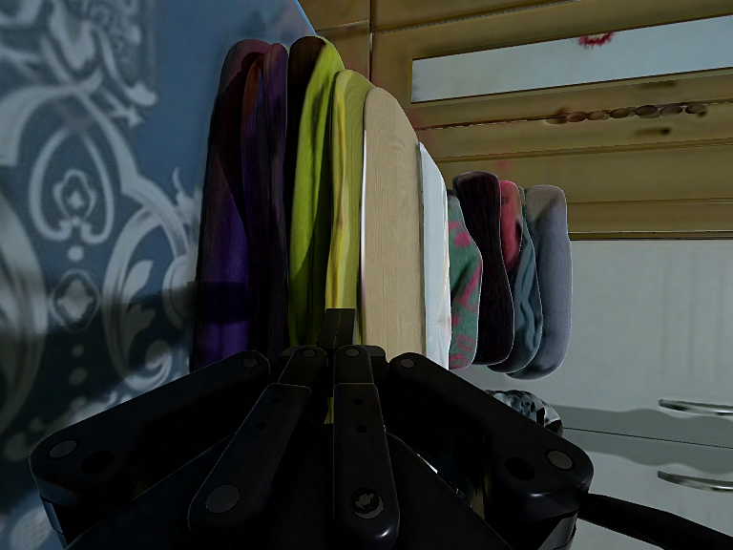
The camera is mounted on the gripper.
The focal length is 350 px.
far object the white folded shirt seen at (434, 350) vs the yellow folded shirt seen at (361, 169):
the white folded shirt
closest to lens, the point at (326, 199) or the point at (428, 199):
the point at (326, 199)
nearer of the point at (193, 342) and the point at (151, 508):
the point at (151, 508)
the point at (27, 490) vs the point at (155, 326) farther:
the point at (155, 326)
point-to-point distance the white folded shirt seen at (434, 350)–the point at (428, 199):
14 centimeters
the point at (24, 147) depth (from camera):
14 centimeters
